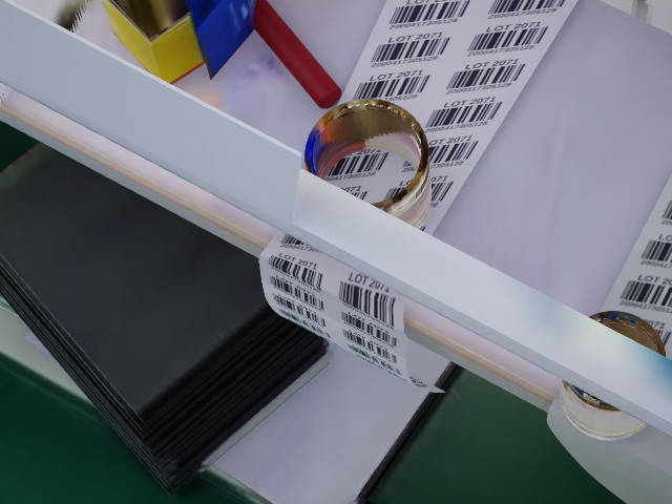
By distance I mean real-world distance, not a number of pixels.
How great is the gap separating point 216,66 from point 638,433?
0.36 m

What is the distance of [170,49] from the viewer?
4.293 feet

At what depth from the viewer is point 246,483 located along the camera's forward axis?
1829mm

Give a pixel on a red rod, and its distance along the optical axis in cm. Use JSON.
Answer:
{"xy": [328, 87], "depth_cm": 131.7}

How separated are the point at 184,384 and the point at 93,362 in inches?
3.03

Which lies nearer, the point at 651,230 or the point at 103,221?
the point at 651,230

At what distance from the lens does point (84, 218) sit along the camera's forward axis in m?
1.75

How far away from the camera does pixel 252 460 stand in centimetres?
183.7

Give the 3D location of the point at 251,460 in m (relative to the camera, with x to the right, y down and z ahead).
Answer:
(-0.074, 0.182, 1.837)

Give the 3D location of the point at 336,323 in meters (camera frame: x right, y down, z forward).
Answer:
(0.000, 0.046, 1.332)

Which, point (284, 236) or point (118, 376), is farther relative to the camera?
point (118, 376)

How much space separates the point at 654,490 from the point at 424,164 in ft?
0.84

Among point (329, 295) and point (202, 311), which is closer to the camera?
point (329, 295)

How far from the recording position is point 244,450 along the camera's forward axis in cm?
184.1

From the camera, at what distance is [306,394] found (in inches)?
73.12

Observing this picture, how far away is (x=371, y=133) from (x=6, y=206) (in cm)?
55.2

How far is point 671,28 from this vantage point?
43.58 inches

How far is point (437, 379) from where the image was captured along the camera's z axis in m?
1.85

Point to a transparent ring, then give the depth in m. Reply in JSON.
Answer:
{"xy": [385, 130], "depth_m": 1.286}
